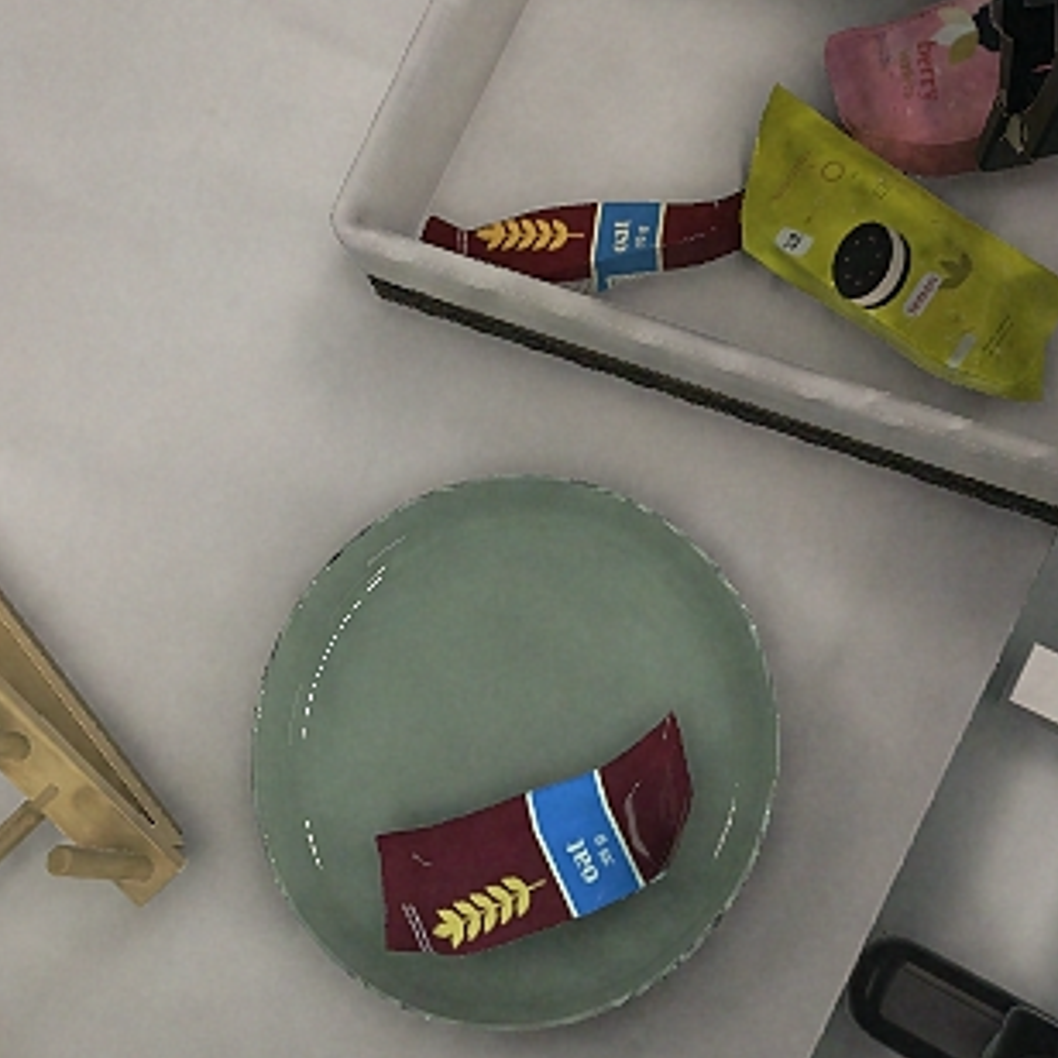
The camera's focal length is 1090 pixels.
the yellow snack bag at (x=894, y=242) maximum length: 12.4 centimetres
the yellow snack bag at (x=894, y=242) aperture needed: 5.3 centimetres
